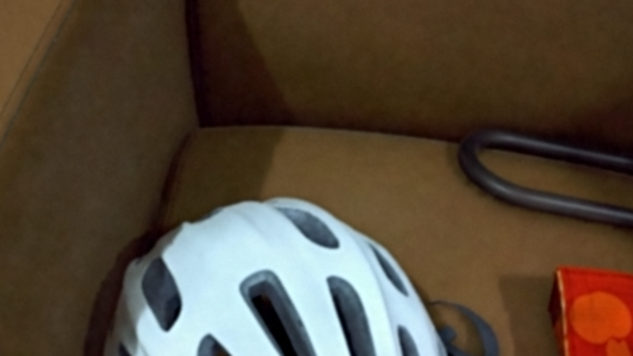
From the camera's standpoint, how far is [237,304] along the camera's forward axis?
1.104 ft

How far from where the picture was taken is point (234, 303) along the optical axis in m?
0.337

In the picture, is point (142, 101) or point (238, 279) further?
point (142, 101)

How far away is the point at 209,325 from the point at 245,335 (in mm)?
21

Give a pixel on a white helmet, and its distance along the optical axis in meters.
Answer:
[341,313], 0.358 meters

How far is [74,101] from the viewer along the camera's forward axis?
323 millimetres

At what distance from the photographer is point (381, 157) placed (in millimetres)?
590

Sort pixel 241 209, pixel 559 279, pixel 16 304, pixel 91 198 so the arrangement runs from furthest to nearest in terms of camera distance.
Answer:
1. pixel 559 279
2. pixel 241 209
3. pixel 91 198
4. pixel 16 304

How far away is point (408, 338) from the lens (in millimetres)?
357

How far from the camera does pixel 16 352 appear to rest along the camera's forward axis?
296 millimetres

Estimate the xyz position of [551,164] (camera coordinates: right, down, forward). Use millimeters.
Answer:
(231, -13, 622)

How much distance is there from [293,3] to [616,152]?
1.160ft

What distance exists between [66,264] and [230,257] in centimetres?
9.3

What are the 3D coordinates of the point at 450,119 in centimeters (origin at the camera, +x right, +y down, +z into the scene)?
(13.2, -5.7, 62.5)

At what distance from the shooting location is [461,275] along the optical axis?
0.506 meters

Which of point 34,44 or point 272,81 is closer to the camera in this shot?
point 34,44

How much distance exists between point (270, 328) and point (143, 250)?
0.467 ft

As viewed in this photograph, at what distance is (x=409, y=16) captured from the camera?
1.747 feet
